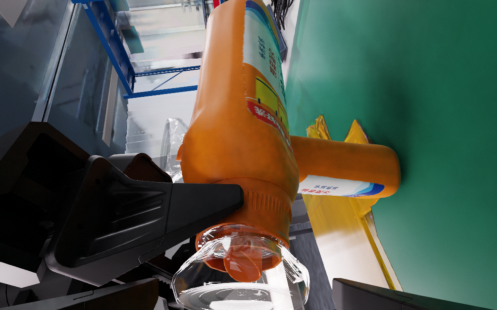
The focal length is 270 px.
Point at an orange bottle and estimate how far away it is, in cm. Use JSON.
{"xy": [348, 166], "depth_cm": 29.6}
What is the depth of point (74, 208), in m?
0.114
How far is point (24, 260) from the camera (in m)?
0.098
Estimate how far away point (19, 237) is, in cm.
11.4
